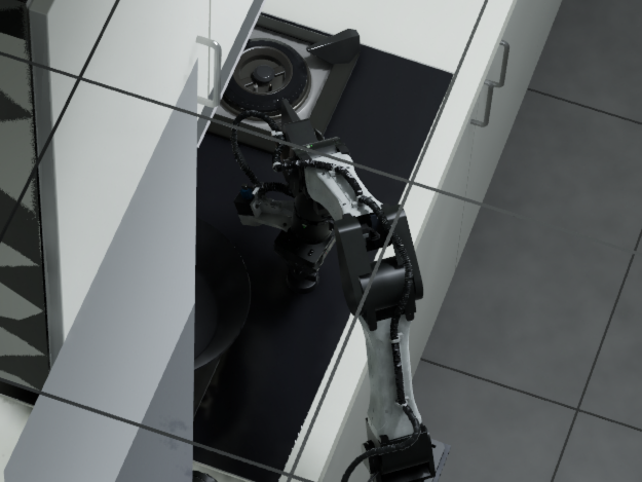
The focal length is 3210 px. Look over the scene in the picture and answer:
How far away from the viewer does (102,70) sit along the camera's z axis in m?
3.050

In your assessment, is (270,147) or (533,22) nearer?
(270,147)

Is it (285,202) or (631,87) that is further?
(631,87)

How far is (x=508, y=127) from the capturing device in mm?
5511

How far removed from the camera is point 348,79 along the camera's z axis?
4.724 metres

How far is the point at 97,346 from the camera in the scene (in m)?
2.728

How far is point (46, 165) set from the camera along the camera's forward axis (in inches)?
117.80

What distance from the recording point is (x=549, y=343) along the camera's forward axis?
17.833 ft

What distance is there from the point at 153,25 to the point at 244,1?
1.363 feet

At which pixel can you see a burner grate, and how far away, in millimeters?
(331,48), 4697 millimeters

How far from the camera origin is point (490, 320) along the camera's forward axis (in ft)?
17.902

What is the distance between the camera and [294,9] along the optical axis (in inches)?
188.89

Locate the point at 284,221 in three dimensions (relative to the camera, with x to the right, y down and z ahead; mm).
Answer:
(-51, -27, 4414)

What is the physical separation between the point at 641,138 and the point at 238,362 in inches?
56.76

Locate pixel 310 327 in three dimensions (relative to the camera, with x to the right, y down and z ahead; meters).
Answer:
(-0.014, 0.121, 4.488)

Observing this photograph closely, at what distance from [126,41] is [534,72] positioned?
2697 mm

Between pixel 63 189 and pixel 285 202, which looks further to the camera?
pixel 285 202

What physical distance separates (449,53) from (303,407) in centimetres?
65.0
